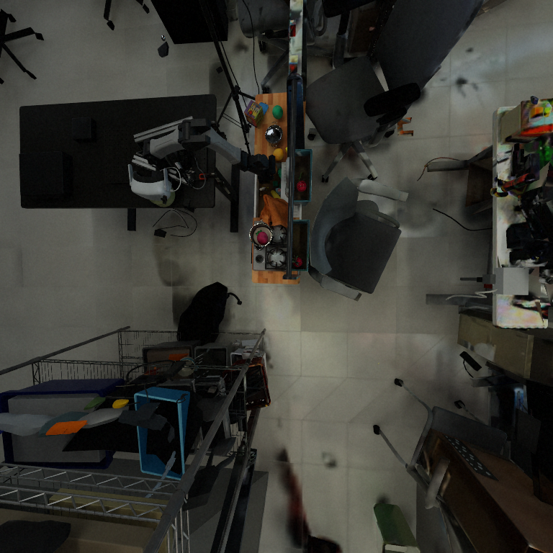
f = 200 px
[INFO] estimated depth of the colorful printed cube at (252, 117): 1.12 m
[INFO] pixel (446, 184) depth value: 1.63 m
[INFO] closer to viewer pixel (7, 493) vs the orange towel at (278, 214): pixel (7, 493)
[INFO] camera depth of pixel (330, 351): 1.76 m
